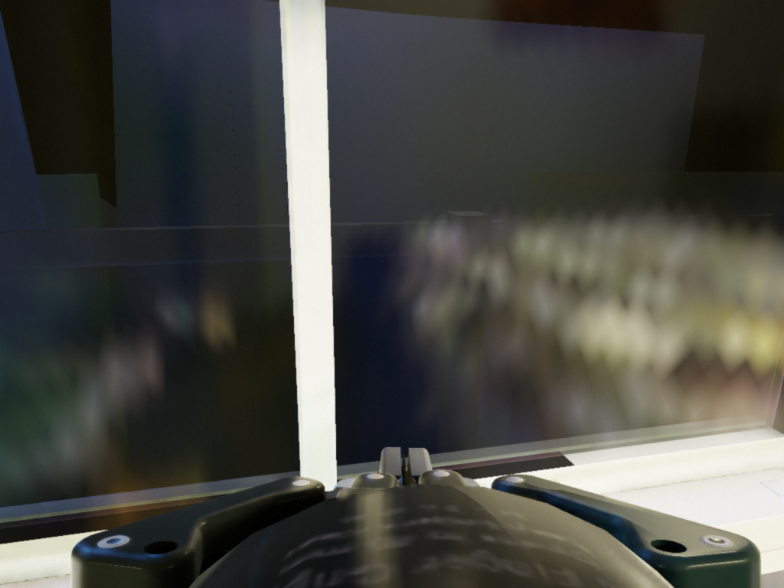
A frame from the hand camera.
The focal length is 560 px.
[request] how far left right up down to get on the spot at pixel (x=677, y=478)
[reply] right by 13.9 centimetres and down by 2.7 centimetres
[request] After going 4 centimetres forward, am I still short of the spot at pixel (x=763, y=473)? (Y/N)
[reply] Y
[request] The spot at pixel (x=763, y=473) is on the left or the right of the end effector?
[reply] right
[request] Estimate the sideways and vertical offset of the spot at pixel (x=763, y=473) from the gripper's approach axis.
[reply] right by 18.5 centimetres and down by 2.6 centimetres
